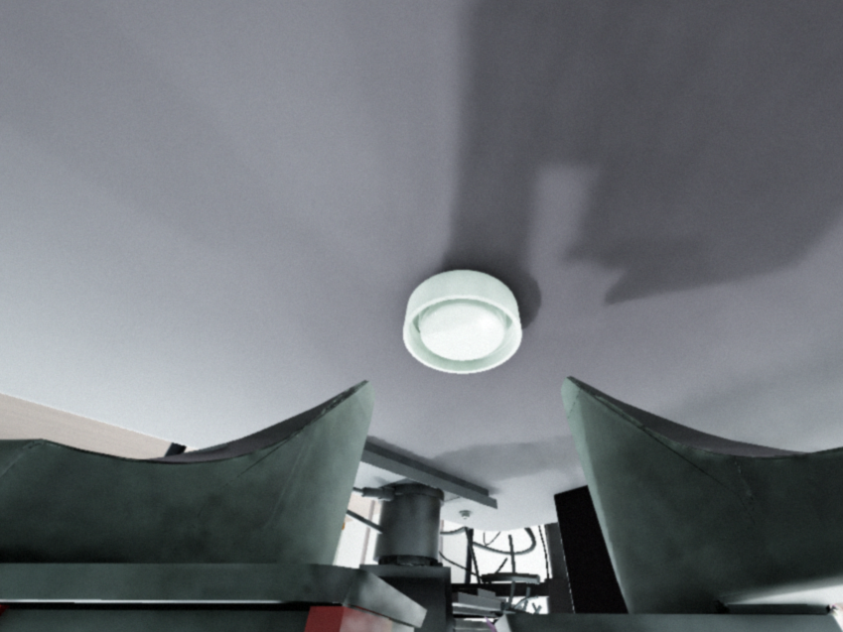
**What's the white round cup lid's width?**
about 5.5 centimeters

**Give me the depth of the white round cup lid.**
about 15.4 centimeters

